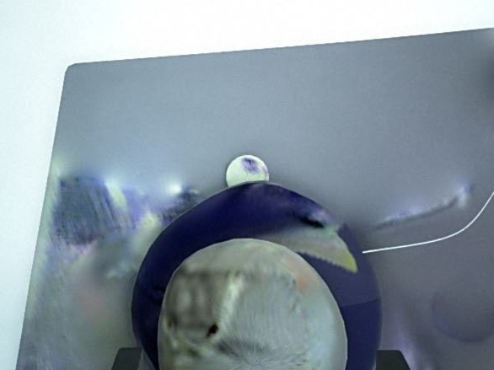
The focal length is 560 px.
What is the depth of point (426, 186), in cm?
26.8
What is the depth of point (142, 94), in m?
0.28
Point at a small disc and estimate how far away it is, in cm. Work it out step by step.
Pixel: (241, 170)
Opposite edges: (226, 172), (266, 166)
Apparent size = √((266 − 226)² + (172 − 166)²) = 40 px
True size ≈ 1.9 cm
Distance from the camera = focal length × true size ÷ apparent size = 560 × 1.9 ÷ 40 = 26.6 cm
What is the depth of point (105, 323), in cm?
26.1
